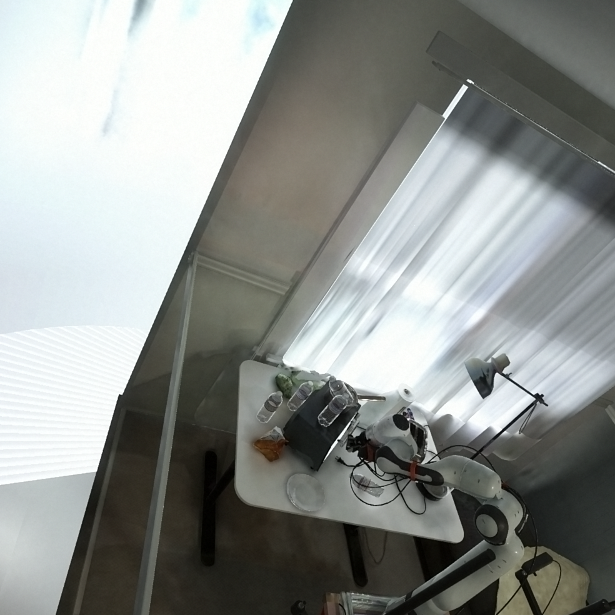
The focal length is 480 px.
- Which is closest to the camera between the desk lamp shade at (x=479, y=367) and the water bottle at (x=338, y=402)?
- the water bottle
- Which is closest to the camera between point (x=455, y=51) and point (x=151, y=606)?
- point (x=455, y=51)
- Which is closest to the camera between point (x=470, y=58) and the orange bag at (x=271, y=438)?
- point (x=470, y=58)
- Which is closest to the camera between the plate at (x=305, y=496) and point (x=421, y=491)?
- the plate at (x=305, y=496)
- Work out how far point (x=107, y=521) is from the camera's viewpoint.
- about 7.6 ft
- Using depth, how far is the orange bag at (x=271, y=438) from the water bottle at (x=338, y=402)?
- about 1.1 ft
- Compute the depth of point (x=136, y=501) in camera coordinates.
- about 8.1 ft
